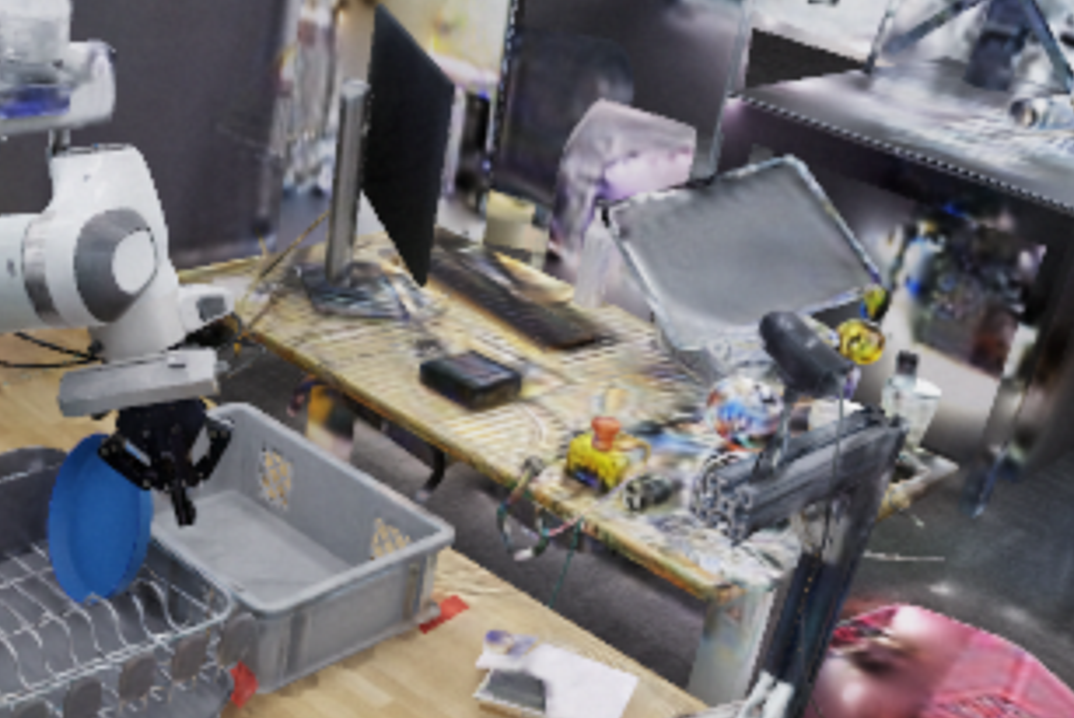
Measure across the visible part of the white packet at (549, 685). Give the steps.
Actual size ~ 17.0 cm
Endpoints: (476, 665), (623, 707)
Size in the image = sqrt((623 - 476)**2 + (707 - 665)**2) = 153 px
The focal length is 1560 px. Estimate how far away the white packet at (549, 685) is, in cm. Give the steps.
Distance = focal length * actual size / size in the image = 1560 * 17.0 / 153 = 173.3 cm
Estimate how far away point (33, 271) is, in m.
1.23
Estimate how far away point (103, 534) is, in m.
1.70
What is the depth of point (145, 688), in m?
1.50
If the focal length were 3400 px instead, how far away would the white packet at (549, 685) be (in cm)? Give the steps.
Distance = focal length * actual size / size in the image = 3400 * 17.0 / 153 = 377.8 cm
